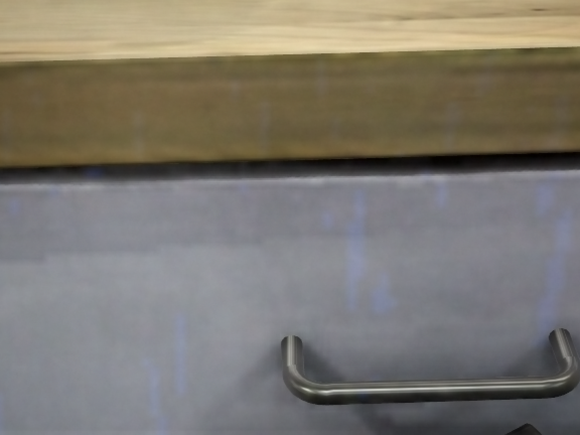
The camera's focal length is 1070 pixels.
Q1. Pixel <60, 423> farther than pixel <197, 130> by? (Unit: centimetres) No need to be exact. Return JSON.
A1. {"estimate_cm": 8}

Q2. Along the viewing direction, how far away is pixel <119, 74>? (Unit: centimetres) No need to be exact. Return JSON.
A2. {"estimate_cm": 33}

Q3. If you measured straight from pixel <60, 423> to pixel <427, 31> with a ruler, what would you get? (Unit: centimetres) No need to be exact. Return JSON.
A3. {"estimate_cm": 21}

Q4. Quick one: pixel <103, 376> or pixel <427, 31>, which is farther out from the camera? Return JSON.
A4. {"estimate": "pixel <103, 376>"}

